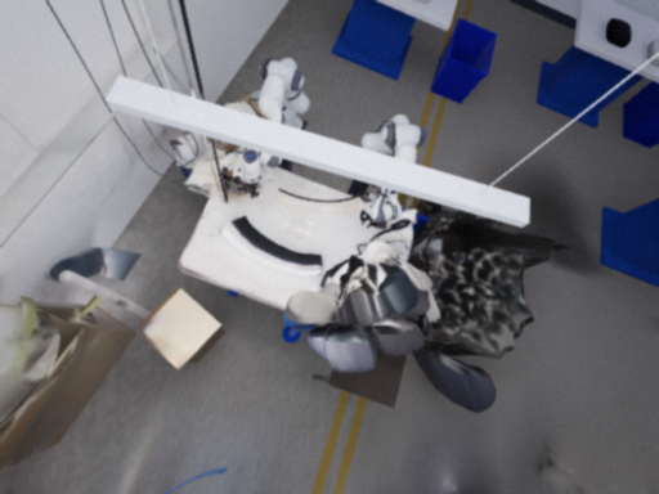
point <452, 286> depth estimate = 8.0 feet
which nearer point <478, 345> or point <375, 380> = point <375, 380>
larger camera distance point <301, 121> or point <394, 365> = point <301, 121>
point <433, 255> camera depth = 8.6 feet
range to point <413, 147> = 5.6 feet
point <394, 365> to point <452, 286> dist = 2.5 feet
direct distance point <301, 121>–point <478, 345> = 6.3 feet
